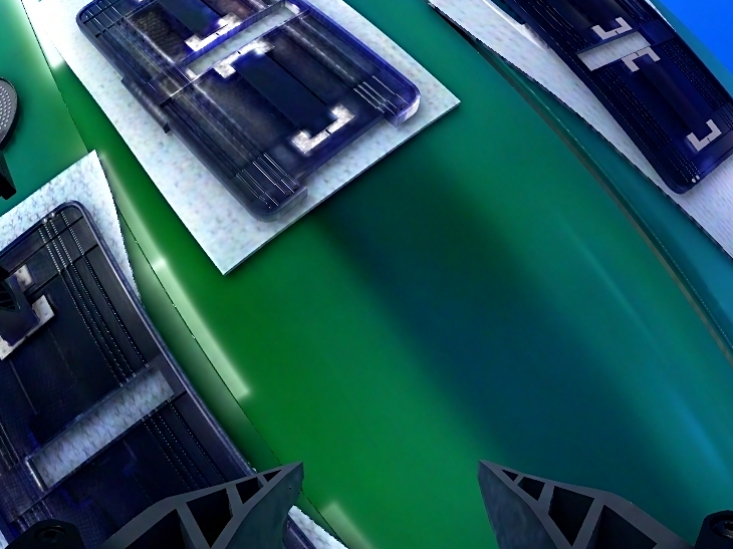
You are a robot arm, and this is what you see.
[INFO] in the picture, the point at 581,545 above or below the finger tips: below
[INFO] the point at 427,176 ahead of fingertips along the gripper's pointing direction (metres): 0.252
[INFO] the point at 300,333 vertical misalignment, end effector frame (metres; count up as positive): -0.011
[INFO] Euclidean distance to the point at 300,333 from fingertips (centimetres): 20.3
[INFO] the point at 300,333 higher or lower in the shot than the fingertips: higher
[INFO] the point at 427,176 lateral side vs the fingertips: right
